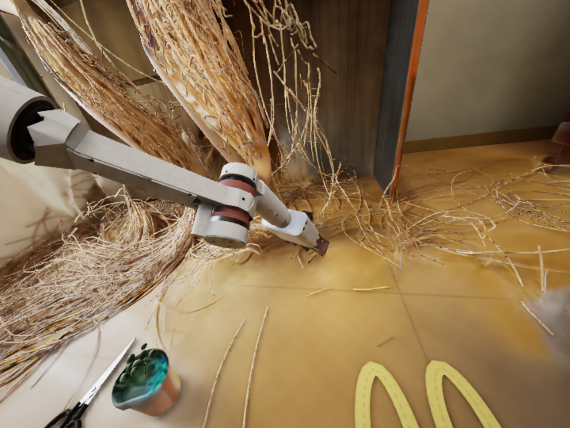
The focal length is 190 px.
Prompt: Find out if the small plant pot near (x=149, y=383) is farther than 55 cm from the camera
Write 1 for yes and 0 for no.
Response: 0

Prompt: Let me know the depth of the spot at (x=527, y=166). Measure in cm.
Response: 77.5 cm.

Prompt: Is the spot at (x=473, y=297) further away from the camera than the spot at (x=431, y=61)? Write 1 for yes and 0 for no.
Response: 0

Prompt: What is the range offset of the spot at (x=484, y=83) behind the spot at (x=11, y=68) in cm?
Response: 64.0 cm.

Prompt: In this picture, how far from the camera is the spot at (x=313, y=63) in cm?
Response: 71.5 cm.

